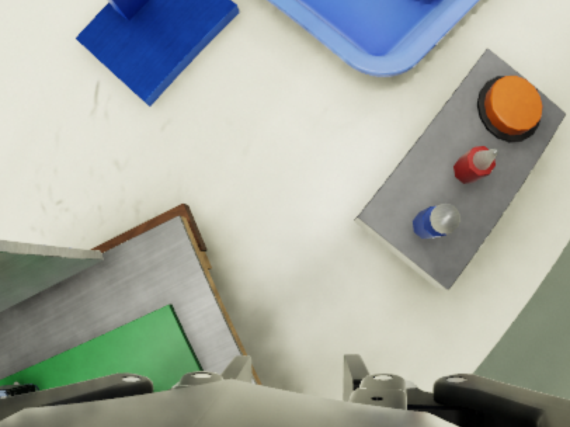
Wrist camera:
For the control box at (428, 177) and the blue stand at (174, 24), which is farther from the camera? the blue stand
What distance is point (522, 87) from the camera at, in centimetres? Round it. 24 centimetres
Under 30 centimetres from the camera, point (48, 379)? yes
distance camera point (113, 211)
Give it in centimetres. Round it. 30 centimetres
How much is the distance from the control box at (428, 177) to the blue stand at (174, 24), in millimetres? 207 millimetres
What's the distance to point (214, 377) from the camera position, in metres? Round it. 0.11 metres
